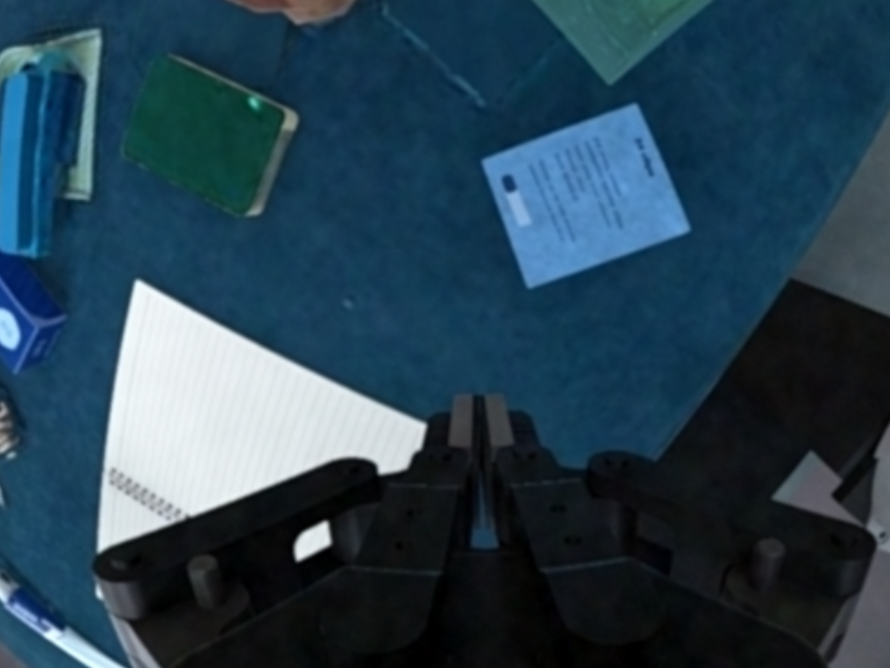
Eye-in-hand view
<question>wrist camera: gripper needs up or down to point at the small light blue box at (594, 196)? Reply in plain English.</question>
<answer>Up, in its own frame.</answer>
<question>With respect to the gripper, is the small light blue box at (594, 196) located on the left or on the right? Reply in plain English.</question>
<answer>For the small light blue box at (594, 196), it's right.</answer>
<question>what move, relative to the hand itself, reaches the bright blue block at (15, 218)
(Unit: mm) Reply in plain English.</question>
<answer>The move is 323 mm left, 63 mm up and 167 mm forward.</answer>
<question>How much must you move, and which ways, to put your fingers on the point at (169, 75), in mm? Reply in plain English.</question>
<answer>I'd say 197 mm left, 150 mm up and 186 mm forward.</answer>
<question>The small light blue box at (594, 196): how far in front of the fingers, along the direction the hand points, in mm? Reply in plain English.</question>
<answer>142 mm or so.</answer>
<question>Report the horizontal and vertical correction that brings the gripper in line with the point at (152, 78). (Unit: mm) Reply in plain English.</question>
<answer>Shift 211 mm left and 150 mm up.</answer>
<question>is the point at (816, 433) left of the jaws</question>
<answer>No</answer>
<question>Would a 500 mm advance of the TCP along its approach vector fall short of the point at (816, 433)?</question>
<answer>No</answer>
